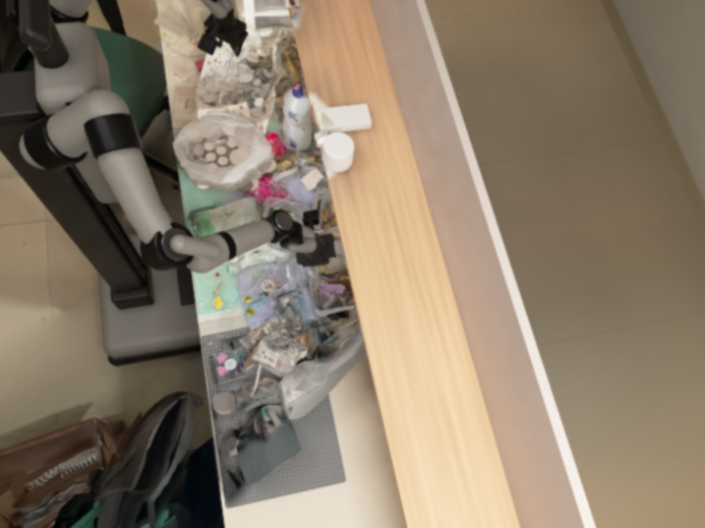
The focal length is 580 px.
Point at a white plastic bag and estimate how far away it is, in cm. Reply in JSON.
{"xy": [261, 158], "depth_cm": 164.2}
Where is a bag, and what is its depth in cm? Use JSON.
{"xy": [224, 61], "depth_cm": 182.0}
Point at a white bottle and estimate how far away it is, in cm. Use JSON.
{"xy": [297, 115], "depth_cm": 161.3}
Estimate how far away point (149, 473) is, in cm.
162.0
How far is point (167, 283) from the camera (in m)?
2.15
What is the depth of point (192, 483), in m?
1.64
